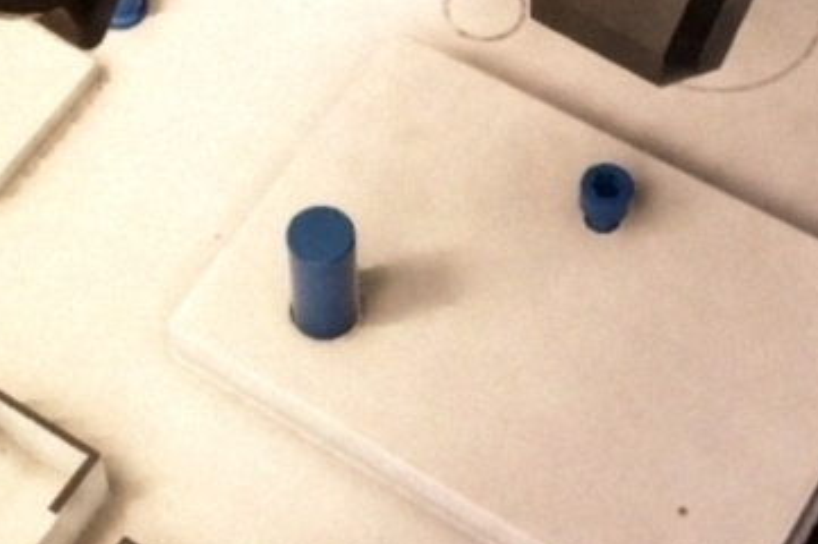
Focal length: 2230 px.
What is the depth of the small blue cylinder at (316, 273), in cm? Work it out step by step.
Physical size ≈ 1.6 cm
Edges: (290, 275), (357, 270)
Apparent size = sqrt((357 - 290)^2 + (275 - 270)^2) = 67 px
Depth = focal length * physical size / apparent size = 2230 * 1.6 / 67 = 53.3 cm
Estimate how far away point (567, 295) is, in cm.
53.9
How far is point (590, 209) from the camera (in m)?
0.54
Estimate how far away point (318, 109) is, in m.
0.59
